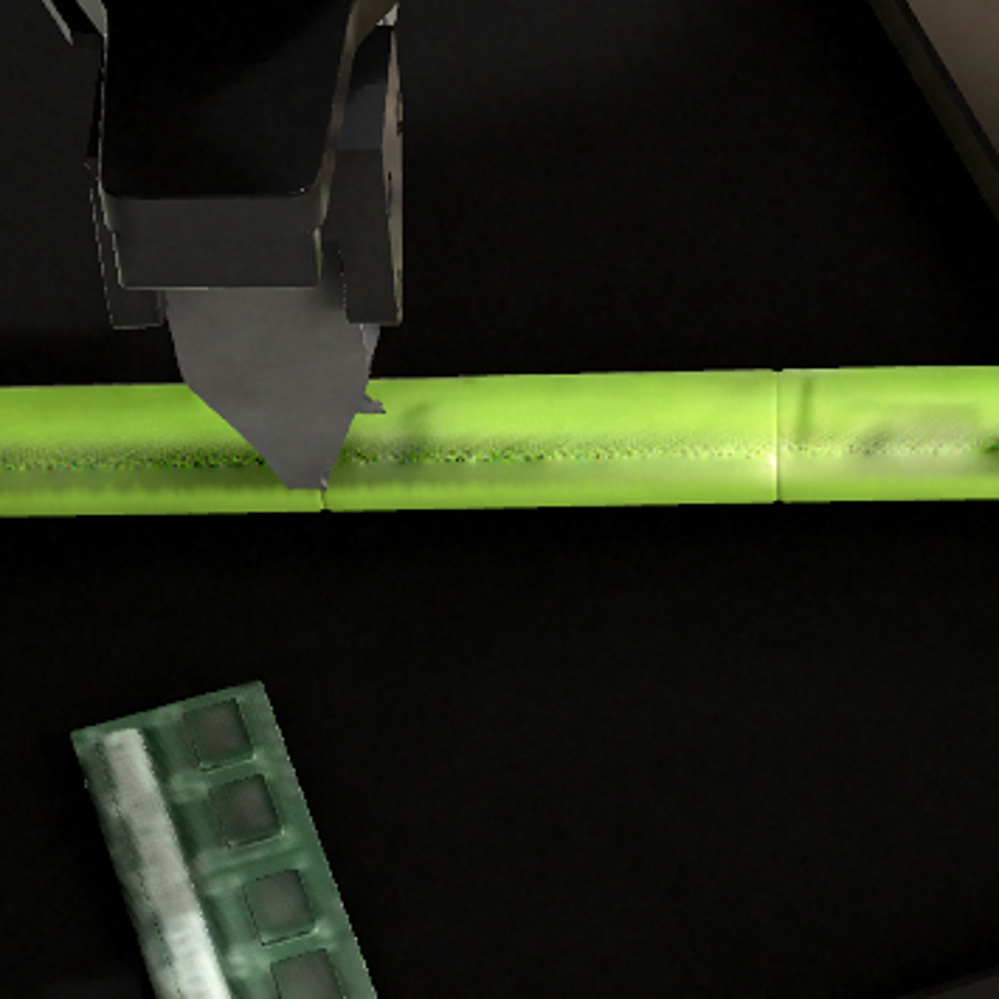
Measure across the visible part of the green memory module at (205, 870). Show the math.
True size ≈ 2.8 cm
Opposite edges: (123, 898), (317, 834)
Apparent size = √((317 - 123)² + (898 - 834)²) = 204 px
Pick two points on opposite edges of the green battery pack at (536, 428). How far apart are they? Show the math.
True size ≈ 1.9 cm
Opposite edges: (536, 374), (538, 506)
Apparent size = √((538 - 536)² + (506 - 374)²) = 132 px
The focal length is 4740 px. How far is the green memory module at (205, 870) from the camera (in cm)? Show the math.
Distance = focal length × true size / apparent size = 4740 × 2.8 / 204 = 65.1 cm
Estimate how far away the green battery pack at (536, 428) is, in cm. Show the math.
Distance = focal length × true size / apparent size = 4740 × 1.9 / 132 = 68.2 cm
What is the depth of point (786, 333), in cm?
72.6
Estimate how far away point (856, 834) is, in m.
0.659
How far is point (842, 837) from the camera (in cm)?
65.9
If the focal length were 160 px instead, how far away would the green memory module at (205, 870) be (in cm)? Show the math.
Distance = focal length × true size / apparent size = 160 × 2.8 / 204 = 2.2 cm
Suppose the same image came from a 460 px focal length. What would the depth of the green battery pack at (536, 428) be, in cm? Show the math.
Distance = focal length × true size / apparent size = 460 × 1.9 / 132 = 6.6 cm
